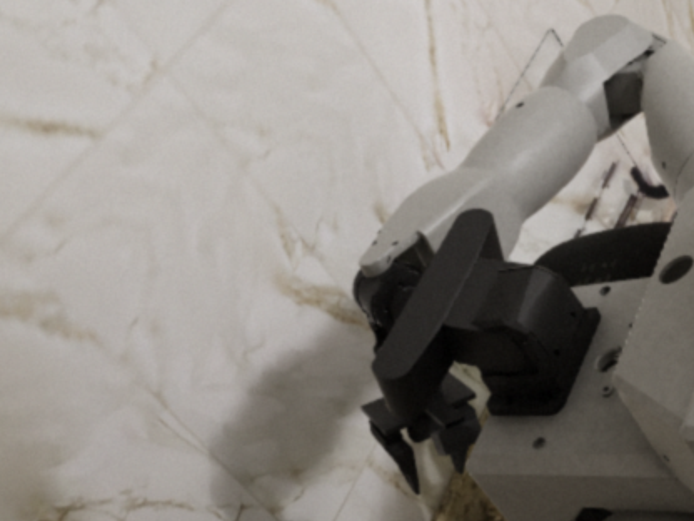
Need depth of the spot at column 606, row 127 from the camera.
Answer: The depth is 44.6 in.
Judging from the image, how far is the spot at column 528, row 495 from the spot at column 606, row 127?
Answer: I'd say 22.3 in.
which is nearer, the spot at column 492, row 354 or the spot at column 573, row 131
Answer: The spot at column 492, row 354 is closest.
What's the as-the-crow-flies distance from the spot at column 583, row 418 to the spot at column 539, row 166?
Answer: 16.8 in or so.
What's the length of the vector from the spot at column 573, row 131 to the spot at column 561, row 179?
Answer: Estimated: 2.1 in.
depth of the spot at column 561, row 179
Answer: 42.0 in.
